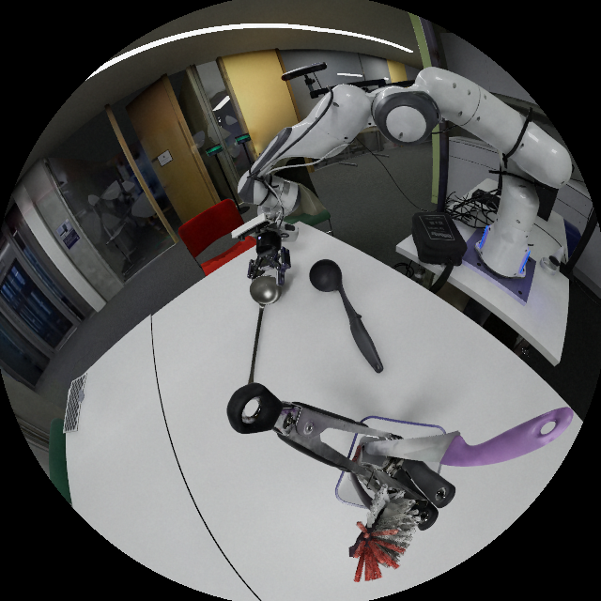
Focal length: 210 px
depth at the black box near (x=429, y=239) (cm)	47.6
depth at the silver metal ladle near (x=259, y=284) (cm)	59.2
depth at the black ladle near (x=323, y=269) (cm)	57.5
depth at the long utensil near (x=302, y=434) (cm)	10.3
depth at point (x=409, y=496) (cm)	11.6
